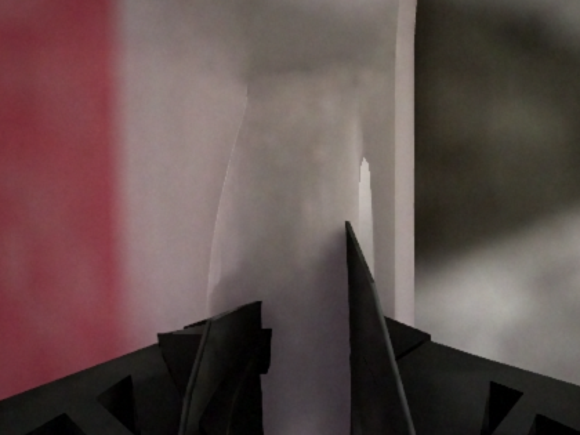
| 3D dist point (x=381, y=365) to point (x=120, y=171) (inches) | 1.6 |
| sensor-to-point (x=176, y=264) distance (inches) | 5.2 |
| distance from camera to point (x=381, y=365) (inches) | 4.0 |
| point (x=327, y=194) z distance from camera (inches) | 4.6 |
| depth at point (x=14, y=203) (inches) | 5.5 |
